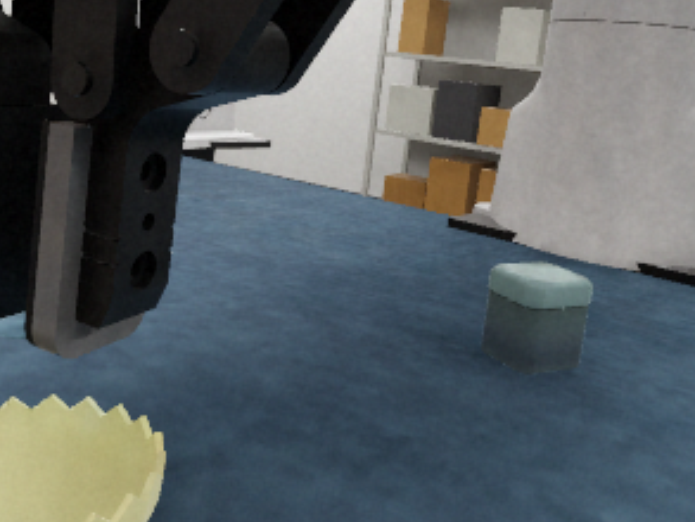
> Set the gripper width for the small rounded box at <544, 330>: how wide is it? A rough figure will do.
3 centimeters
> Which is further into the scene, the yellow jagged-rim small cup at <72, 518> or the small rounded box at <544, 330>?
the small rounded box
